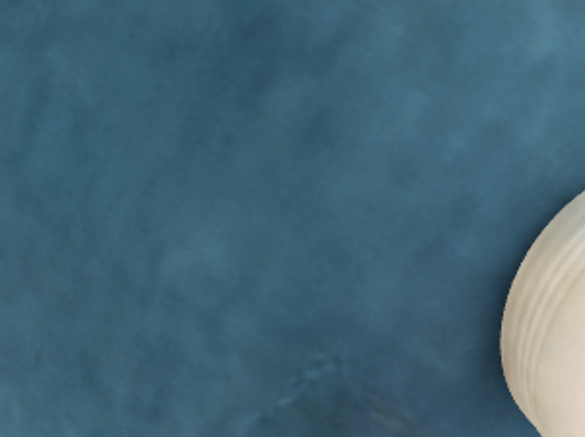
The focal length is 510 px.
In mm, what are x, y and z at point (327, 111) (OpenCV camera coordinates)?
(9, -30, 143)

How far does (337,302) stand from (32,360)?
13.2 cm

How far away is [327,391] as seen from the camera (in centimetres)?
17.0

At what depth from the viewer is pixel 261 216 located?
155mm

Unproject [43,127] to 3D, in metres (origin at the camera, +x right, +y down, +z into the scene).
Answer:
(-0.085, -0.032, 0.159)

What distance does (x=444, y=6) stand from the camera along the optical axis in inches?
5.05

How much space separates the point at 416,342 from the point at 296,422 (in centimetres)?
5.5

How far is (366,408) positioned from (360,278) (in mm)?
50

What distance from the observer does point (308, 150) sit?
0.481ft

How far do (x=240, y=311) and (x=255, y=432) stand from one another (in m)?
0.05

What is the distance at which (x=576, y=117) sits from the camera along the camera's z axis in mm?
129

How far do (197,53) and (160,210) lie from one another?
5.0 centimetres

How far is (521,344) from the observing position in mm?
136

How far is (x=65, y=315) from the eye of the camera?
180 mm

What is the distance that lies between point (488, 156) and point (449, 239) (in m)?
0.03

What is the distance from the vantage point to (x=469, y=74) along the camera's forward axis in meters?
0.13

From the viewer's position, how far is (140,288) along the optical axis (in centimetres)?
17.0

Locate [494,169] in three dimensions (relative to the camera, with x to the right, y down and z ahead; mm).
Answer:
(57, -15, 138)
